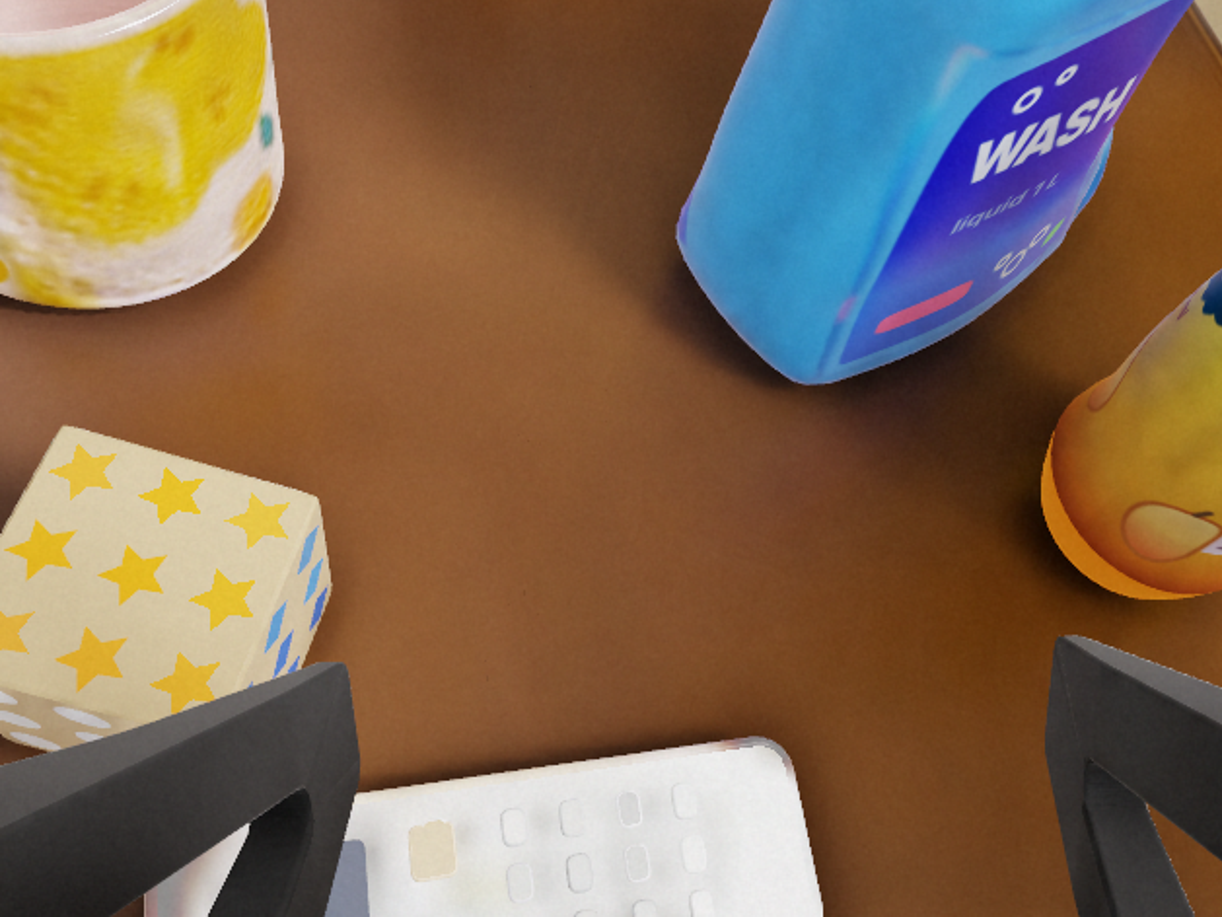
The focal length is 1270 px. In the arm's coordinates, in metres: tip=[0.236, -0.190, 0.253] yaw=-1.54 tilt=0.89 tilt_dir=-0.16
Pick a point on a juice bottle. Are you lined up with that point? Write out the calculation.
Juice bottle: at (1219, 446)
Going straight down, the gripper lands at: (553, 915)
Gap right in the image: about 0.143 m
Gap up in the image: about 0.101 m
Image right, in the arm's axes = (cos(yaw), sin(yaw)) = (cos(-1.54), sin(-1.54)) = (0.031, -1.000)
Image up, in the arm's axes = (-sin(yaw), cos(yaw)) = (1.000, 0.031)
Move = gap right * image right + gap up * image up = 0.143 * (0.031, -1.000) + 0.101 * (1.000, 0.031) = (0.105, -0.140) m
Target = tip + move = (0.236, -0.190) + (0.105, -0.140) = (0.341, -0.330) m
Distance to move = sqrt(0.105^2 + (-0.140)^2) = 0.175 m
Lined up (within 0.02 m)? 0.175 >= 0.02, so no
